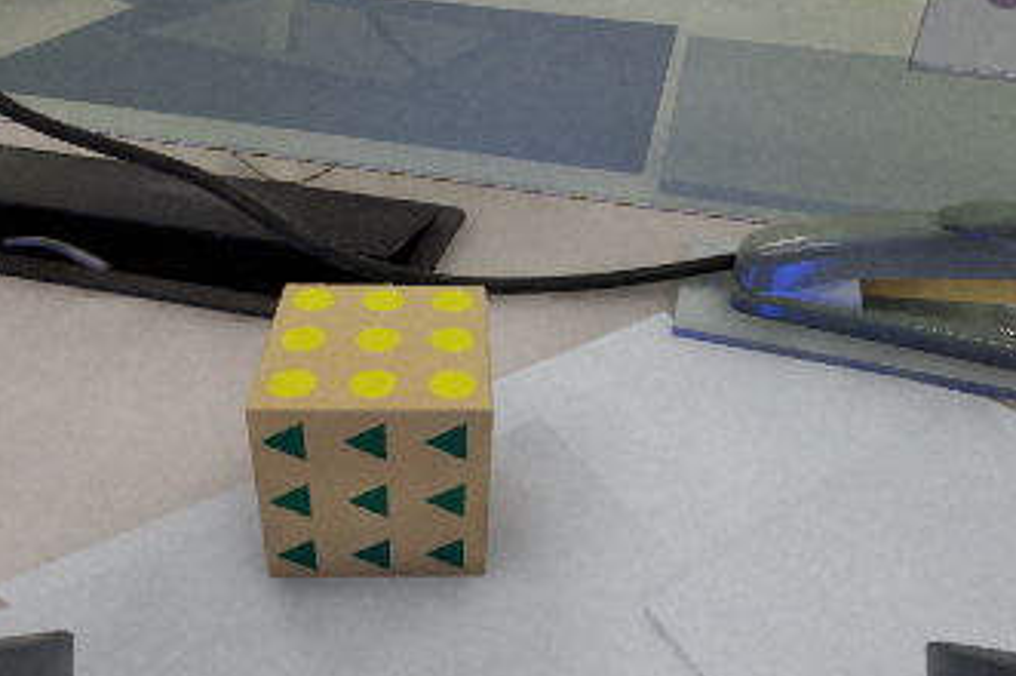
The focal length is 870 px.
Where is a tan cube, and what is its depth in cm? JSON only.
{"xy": [412, 388], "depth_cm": 20.8}
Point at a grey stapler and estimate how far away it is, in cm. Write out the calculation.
Position in the image: (1014, 247)
Opposite edges: (913, 349), (941, 209)
Span in the image = √((941 - 913)² + (349 - 209)²) = 143 px
Real span ≈ 5.3 cm
Distance = focal length × real span / span in the image = 870 × 5.3 / 143 = 32.2 cm
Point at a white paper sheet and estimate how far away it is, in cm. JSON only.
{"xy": [655, 397], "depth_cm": 30.4}
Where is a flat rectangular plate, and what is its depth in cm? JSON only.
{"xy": [698, 314], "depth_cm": 34.3}
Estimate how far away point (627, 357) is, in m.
0.324
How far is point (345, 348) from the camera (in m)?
0.221
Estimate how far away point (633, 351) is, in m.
0.327
